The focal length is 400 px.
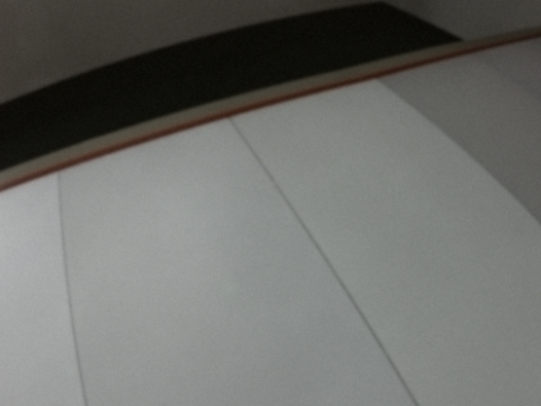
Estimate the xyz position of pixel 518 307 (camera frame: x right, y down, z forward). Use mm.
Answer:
(374, 152, 515)

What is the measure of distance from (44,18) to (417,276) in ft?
6.107

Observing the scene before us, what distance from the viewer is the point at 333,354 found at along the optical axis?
48.6cm

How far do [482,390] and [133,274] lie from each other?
1.703 feet

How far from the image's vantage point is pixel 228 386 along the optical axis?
1.505 ft

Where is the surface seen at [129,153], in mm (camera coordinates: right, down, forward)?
(-281, -101, 773)

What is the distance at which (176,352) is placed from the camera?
48.8 cm

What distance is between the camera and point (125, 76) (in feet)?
5.669

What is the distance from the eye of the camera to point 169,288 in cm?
55.7

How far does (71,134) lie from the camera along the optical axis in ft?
4.615

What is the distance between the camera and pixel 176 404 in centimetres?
44.0

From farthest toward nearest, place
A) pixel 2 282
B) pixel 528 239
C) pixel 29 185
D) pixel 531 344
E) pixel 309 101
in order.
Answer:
1. pixel 309 101
2. pixel 29 185
3. pixel 528 239
4. pixel 2 282
5. pixel 531 344

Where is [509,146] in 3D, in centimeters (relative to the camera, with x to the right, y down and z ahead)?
(52.0, -11.8, 76.7)

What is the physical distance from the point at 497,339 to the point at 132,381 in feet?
1.621

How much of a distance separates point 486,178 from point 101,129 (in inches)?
51.08

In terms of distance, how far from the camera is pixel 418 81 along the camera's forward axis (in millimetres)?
944

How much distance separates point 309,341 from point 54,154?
66.8 centimetres

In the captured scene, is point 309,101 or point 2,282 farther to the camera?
point 309,101

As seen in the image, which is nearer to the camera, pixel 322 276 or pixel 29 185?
pixel 322 276

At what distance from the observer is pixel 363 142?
2.544 feet

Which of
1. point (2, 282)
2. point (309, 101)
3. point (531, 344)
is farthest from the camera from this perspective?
point (309, 101)

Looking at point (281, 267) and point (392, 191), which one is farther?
point (392, 191)

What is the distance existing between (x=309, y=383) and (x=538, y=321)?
35.6cm
